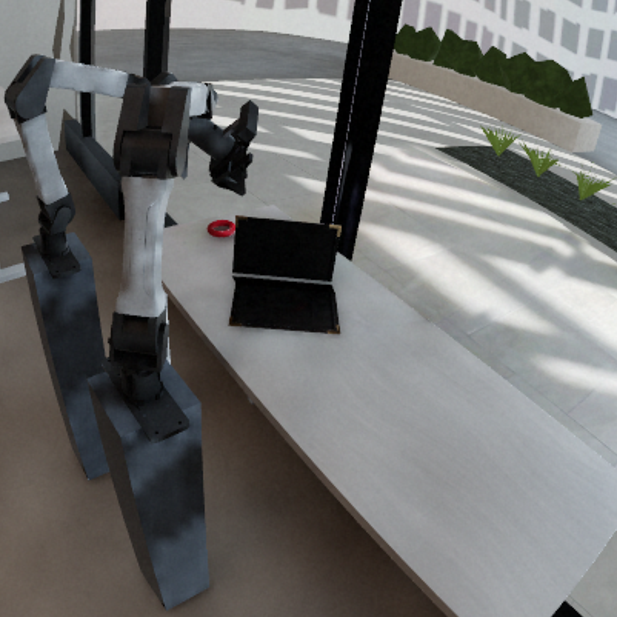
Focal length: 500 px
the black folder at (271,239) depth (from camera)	1059 mm
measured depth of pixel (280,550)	1350 mm
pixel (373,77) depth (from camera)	1094 mm
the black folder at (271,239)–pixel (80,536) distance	1026 mm
